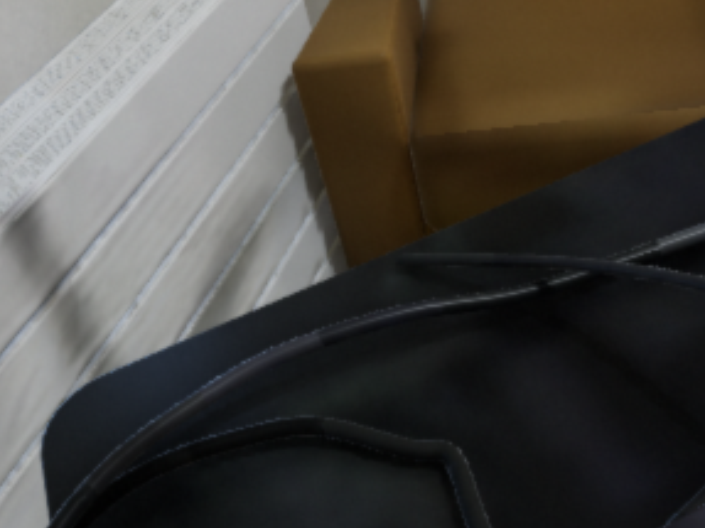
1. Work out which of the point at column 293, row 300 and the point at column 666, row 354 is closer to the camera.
point at column 666, row 354
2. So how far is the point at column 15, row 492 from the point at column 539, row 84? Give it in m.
0.629
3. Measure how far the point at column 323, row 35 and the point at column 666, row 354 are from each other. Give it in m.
0.751
